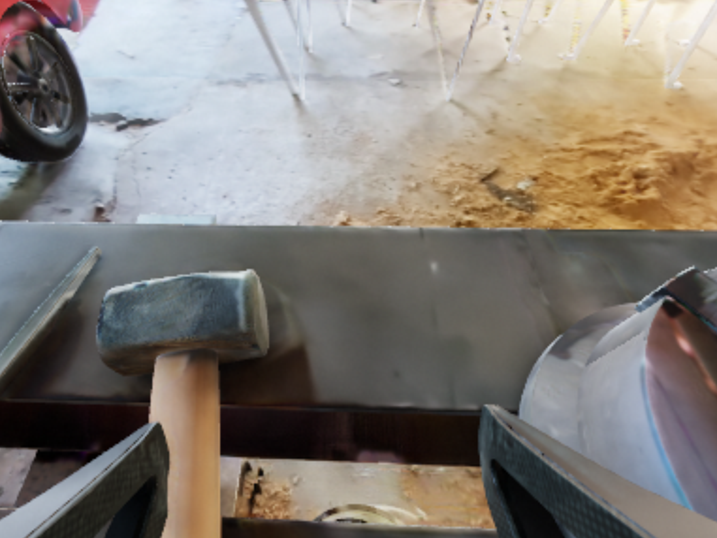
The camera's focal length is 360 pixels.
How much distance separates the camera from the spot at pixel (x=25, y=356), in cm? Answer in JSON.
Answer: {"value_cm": 20.2}
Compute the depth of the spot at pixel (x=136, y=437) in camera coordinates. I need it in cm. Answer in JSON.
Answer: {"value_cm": 7.7}
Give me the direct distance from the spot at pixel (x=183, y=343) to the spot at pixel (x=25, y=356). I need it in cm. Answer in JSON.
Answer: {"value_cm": 12.2}
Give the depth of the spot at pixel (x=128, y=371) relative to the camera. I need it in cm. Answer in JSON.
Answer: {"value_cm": 19.1}
